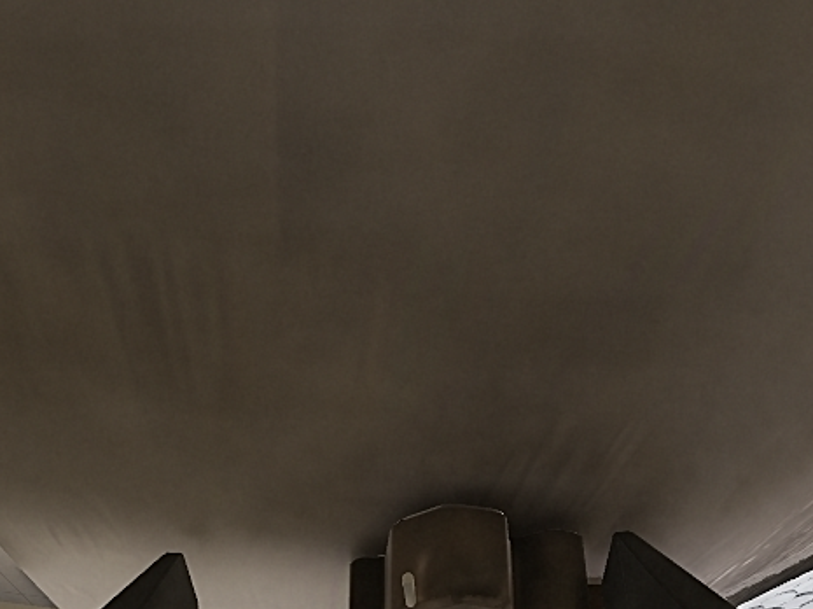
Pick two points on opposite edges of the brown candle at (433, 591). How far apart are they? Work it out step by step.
Actual size ≈ 4.1 cm
Endpoints: (348, 596), (587, 582)
Size in pixels = √((587 - 348)² + (596 - 582)²) = 239 px
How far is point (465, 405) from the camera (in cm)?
8.5
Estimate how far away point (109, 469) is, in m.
0.10
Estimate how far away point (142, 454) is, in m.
0.10
